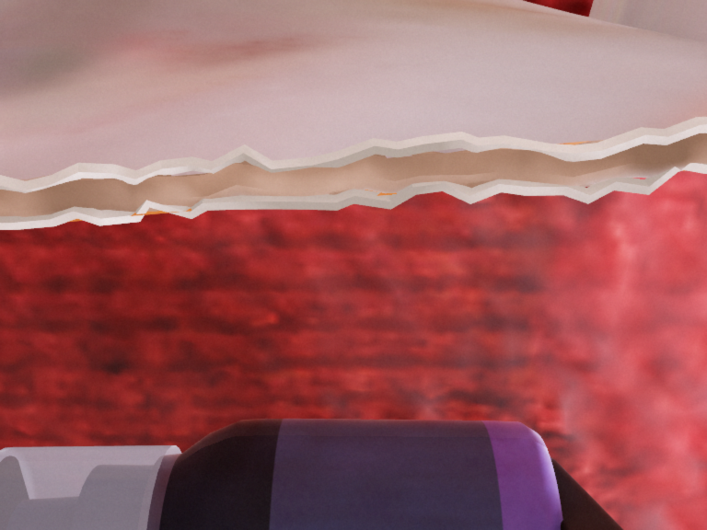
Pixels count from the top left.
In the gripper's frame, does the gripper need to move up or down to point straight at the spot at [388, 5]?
Up

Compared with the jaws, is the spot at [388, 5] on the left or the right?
Right

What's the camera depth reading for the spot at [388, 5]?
Approximately 73 mm

